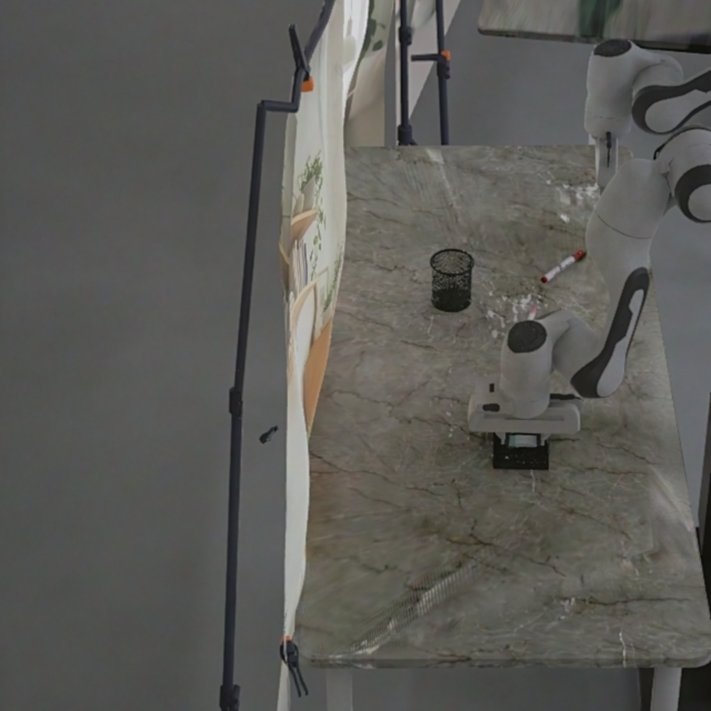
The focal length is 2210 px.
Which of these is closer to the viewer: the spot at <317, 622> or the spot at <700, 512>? The spot at <317, 622>
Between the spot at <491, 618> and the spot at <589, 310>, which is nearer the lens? The spot at <491, 618>
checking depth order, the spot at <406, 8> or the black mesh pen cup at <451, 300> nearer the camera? The black mesh pen cup at <451, 300>
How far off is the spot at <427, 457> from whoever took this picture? About 4.06 metres
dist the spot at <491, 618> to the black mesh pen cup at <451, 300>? About 0.91 metres
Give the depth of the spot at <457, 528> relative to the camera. About 3.90 metres
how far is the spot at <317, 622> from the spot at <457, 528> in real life About 0.34 metres
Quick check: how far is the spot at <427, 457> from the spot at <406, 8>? About 1.62 metres
